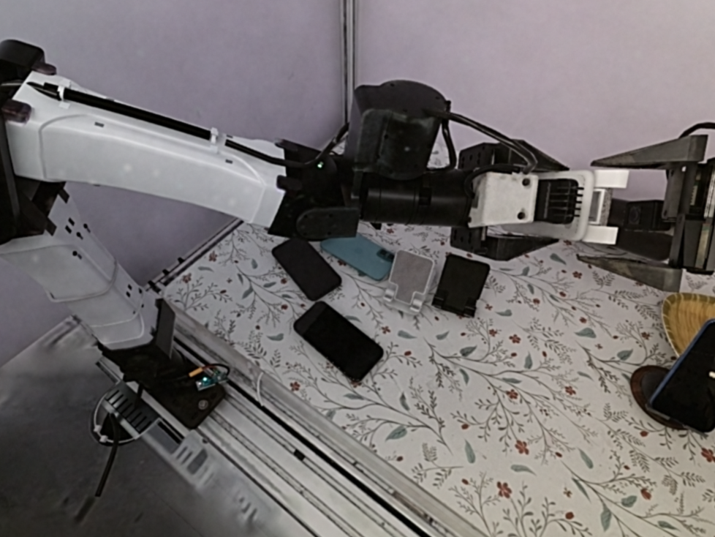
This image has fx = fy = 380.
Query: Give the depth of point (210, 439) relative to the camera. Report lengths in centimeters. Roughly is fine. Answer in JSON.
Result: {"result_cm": 53}
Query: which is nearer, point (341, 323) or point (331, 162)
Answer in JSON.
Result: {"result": "point (331, 162)"}
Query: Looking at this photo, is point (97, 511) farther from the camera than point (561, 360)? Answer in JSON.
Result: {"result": false}
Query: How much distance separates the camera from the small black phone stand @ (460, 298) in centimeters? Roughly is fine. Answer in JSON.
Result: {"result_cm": 64}
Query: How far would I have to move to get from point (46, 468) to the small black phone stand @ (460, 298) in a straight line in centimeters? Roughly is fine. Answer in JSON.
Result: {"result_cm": 64}
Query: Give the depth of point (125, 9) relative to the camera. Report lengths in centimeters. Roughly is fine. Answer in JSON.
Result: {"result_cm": 51}
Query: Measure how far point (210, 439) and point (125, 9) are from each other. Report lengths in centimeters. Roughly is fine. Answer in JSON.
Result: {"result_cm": 60}
